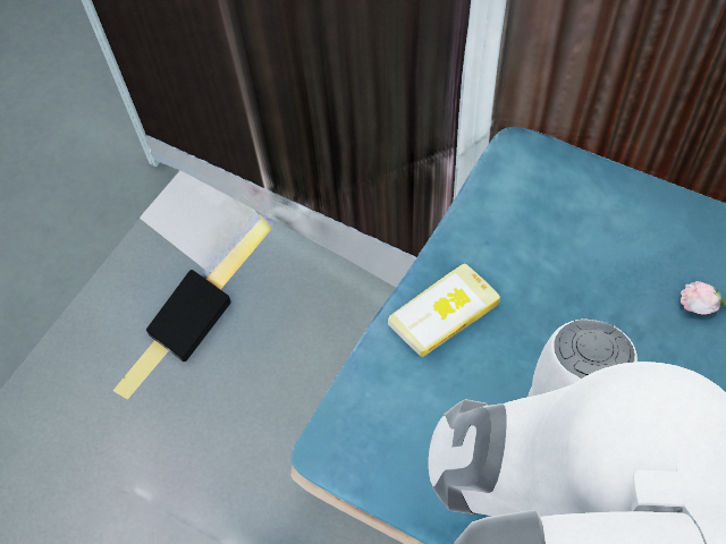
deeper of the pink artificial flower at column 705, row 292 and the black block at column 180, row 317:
black block
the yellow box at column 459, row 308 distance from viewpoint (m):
1.2
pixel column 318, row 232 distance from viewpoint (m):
2.0
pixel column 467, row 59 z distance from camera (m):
1.3
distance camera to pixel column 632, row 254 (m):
1.3
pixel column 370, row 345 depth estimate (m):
1.2
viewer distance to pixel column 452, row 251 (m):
1.3
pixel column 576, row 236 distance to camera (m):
1.3
